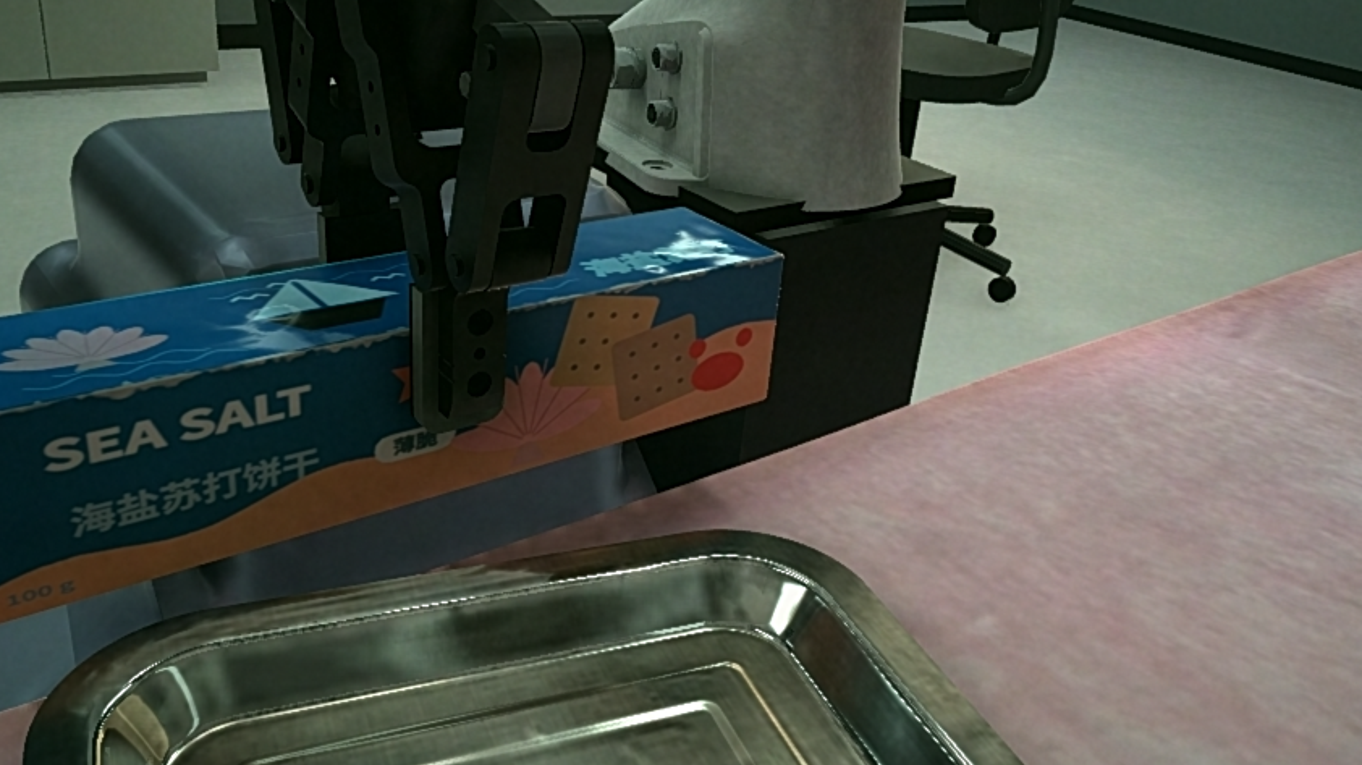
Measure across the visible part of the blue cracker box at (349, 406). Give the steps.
Real size ~ 6.6 cm
Edge pixels: (327, 263), (367, 515)
Size in pixels = sqrt((367 - 327)**2 + (515 - 263)**2) = 255 px
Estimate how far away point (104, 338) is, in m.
0.26
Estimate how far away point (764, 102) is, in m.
0.61
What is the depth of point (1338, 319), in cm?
57.9
